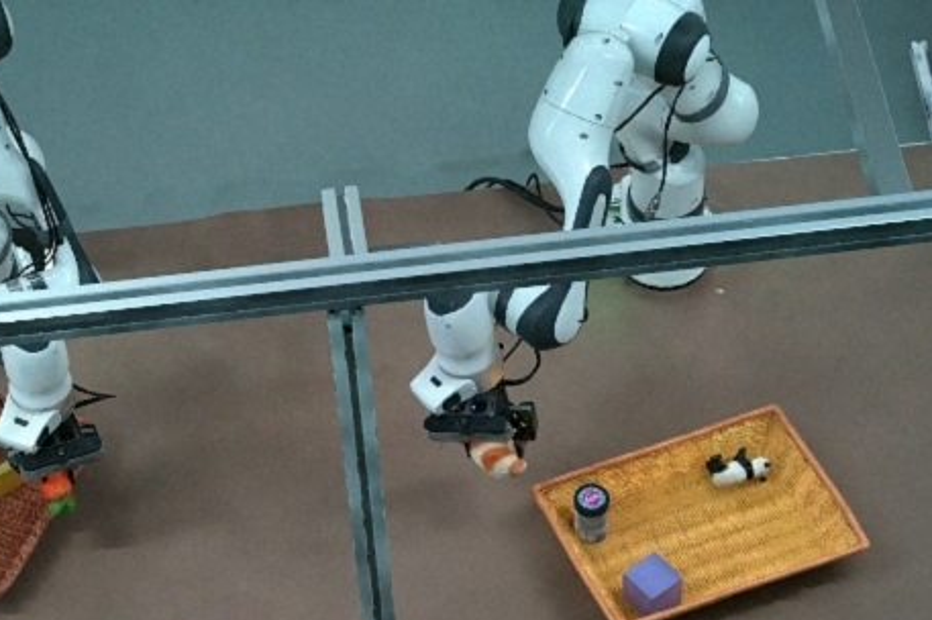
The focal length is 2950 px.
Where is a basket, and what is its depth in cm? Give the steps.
Location: (684, 508)
Opposite edges: (573, 562), (825, 473)
Size in the image = √((825 - 573)² + (562 - 473)²) = 267 px
Actual size ≈ 39.6 cm
Depth = focal length · actual size / size in the image = 2950 · 39.6 / 267 = 437.5 cm
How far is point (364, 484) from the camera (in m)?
3.354
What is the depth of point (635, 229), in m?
3.117
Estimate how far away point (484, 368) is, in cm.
404.8
